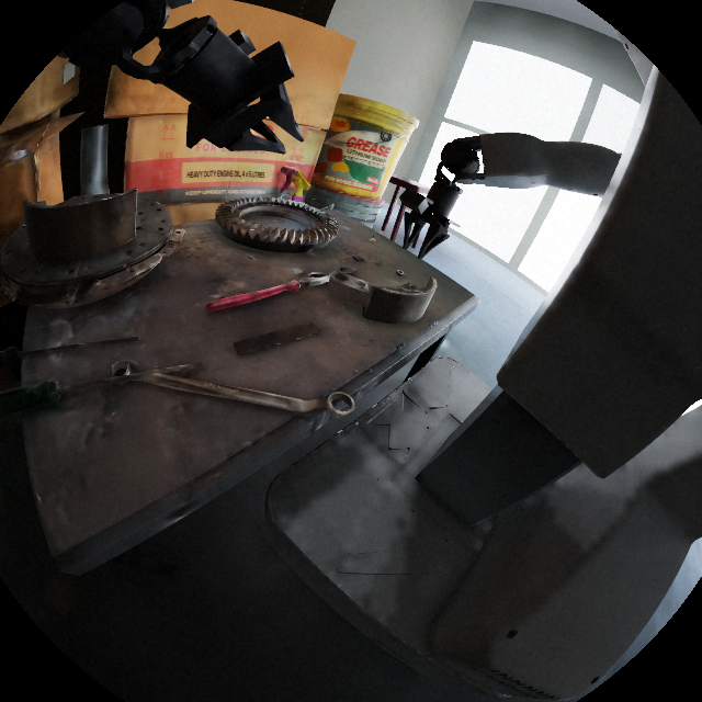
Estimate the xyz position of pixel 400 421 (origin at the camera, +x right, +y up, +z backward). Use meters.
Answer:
(0.080, -0.113, -0.445)

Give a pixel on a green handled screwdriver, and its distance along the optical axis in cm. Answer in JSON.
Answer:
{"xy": [51, 396], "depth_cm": 16.7}

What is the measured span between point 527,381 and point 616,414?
0.286 ft

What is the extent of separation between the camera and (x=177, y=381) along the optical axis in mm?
244

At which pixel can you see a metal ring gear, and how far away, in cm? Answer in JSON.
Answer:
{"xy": [299, 240], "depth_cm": 50.0}

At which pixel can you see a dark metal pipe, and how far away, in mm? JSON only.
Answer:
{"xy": [92, 181], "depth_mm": 420}

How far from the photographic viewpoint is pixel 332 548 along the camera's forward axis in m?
0.277

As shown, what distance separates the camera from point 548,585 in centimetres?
15.5

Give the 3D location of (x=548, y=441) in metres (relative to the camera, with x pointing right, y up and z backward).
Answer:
(0.194, -0.089, -0.225)

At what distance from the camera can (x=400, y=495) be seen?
1.152 feet

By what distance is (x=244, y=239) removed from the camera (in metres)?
0.485

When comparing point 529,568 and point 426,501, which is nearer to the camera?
point 529,568

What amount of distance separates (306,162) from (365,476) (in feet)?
3.123

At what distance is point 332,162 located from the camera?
0.834 metres

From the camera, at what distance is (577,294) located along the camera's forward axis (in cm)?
15.8

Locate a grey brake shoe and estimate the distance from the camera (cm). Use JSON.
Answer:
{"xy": [396, 302], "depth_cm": 41.0}

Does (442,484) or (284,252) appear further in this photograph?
(284,252)

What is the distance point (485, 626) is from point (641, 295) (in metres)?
0.300

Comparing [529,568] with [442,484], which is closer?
[529,568]

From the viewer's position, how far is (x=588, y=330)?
160mm

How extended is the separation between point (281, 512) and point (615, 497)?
0.379 m

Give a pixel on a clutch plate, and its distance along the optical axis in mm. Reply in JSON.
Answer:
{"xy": [155, 219], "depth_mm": 357}
